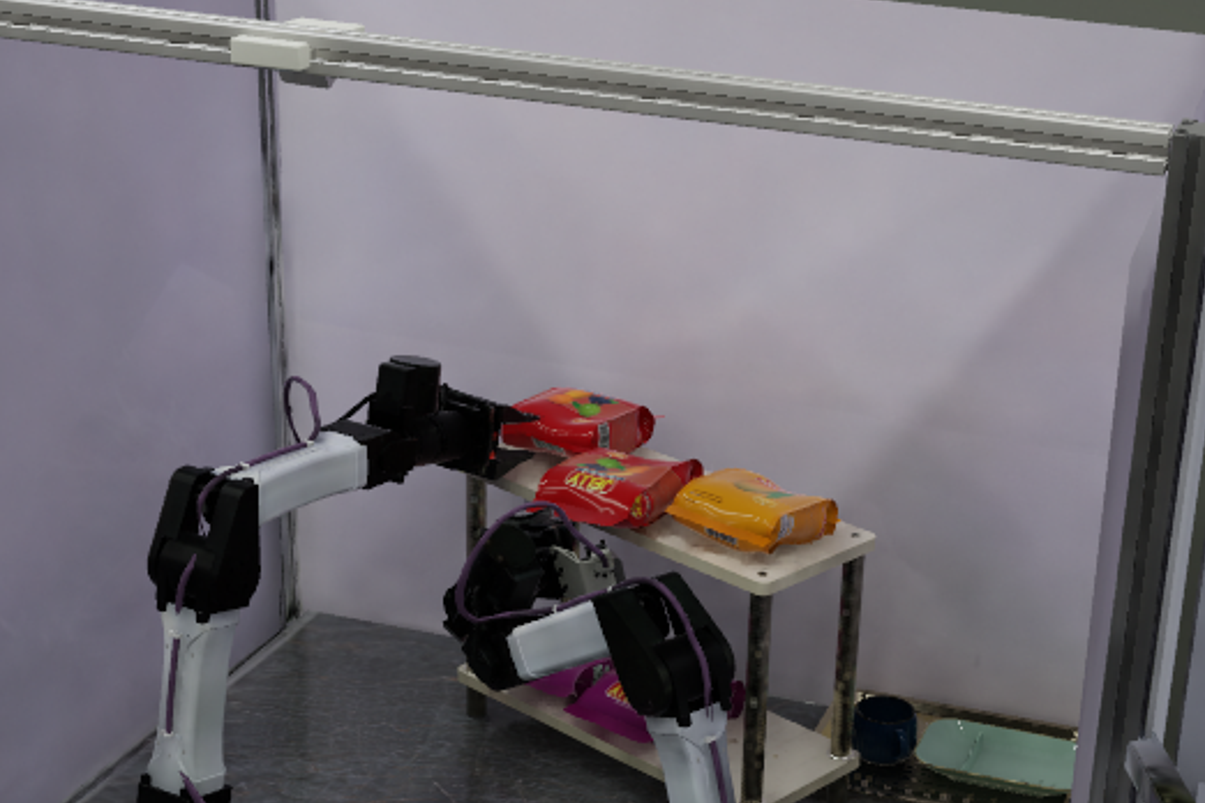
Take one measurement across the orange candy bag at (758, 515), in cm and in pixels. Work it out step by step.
True size ≈ 16.7 cm
Edge pixels: (681, 489), (821, 537)
Size in the image = √((821 - 681)² + (537 - 489)²) = 148 px
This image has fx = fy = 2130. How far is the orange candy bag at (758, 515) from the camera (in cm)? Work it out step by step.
Depth = focal length · true size / size in the image = 2130 · 16.7 / 148 = 240.3 cm
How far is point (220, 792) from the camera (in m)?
2.170
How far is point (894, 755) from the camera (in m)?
2.620
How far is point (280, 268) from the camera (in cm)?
278.2
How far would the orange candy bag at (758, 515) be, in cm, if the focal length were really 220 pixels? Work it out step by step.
Depth = focal length · true size / size in the image = 220 · 16.7 / 148 = 24.8 cm
